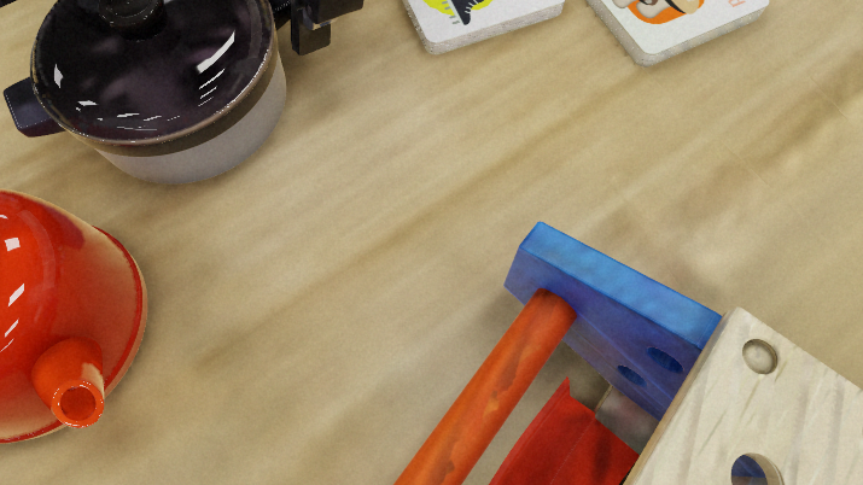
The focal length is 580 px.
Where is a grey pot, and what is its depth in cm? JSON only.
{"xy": [210, 144], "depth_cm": 31.1}
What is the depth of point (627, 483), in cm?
17.2
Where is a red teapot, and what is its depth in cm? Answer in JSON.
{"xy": [45, 350], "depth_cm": 23.6}
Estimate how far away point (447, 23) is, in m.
0.378
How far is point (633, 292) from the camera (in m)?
0.208
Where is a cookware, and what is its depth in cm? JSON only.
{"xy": [144, 75], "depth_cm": 28.7}
